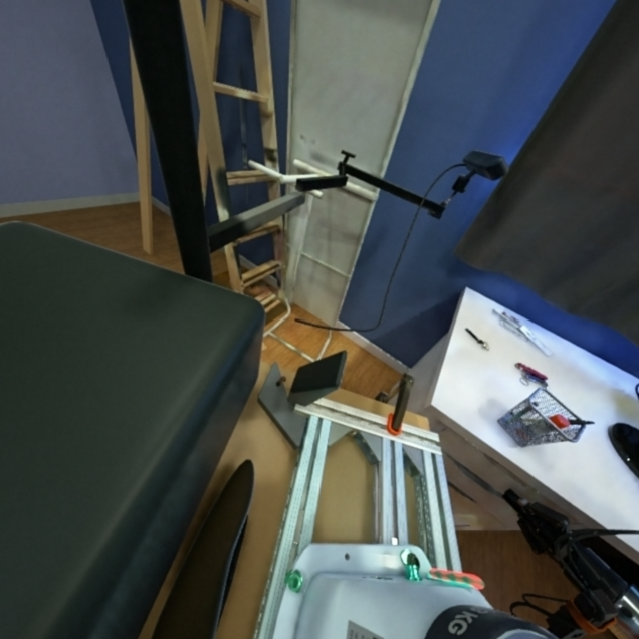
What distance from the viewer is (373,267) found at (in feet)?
4.147

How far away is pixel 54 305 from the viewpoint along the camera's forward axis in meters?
0.210

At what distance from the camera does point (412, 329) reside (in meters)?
1.322

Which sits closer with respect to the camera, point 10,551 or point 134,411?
point 10,551

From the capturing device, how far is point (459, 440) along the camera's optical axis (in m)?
0.574

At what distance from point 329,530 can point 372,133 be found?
105.9 cm

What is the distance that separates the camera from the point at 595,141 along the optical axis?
59.7 centimetres

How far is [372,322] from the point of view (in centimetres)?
146.3

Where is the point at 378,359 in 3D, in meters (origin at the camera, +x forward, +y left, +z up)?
(1.576, -0.421, -0.283)

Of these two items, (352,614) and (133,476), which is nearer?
(133,476)

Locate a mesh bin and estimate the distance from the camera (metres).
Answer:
(512, 432), 0.529 metres

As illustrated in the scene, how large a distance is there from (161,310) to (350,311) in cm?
134.5

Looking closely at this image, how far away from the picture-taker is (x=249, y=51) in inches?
41.64

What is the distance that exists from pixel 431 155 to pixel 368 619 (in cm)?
121.6

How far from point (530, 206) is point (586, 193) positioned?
0.156 metres

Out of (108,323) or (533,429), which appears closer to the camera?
(108,323)

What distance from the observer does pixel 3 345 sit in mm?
177

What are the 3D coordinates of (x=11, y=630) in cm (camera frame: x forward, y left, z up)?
(10.0, 14.1, -14.2)
